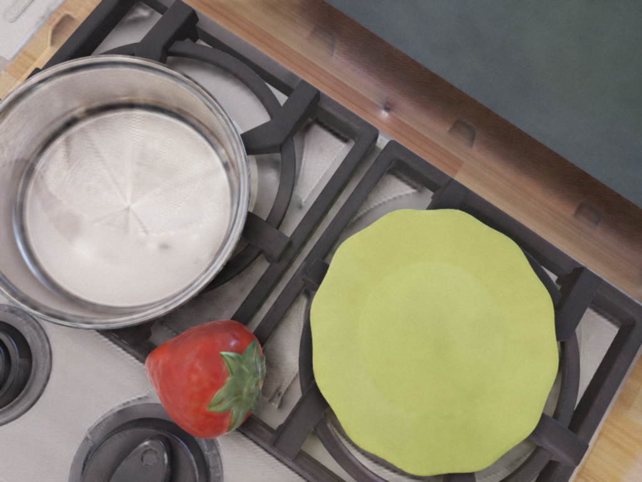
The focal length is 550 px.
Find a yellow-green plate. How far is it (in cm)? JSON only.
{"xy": [475, 331], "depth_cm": 21.5}
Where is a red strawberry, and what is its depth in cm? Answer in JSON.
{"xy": [195, 387], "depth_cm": 18.0}
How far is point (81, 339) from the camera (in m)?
0.23
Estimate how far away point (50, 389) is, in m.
0.22
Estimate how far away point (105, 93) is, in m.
0.22
